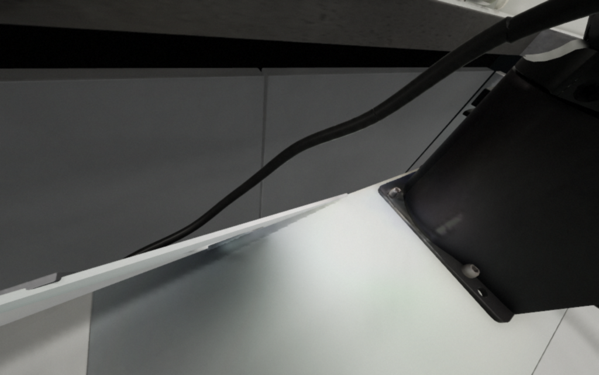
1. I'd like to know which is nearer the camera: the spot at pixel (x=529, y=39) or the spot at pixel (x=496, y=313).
the spot at pixel (x=496, y=313)
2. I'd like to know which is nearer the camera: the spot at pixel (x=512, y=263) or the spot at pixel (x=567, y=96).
the spot at pixel (x=567, y=96)
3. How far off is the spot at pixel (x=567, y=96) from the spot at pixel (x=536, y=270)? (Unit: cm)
7.4 centimeters
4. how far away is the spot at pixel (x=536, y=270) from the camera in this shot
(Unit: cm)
8.7 centimeters
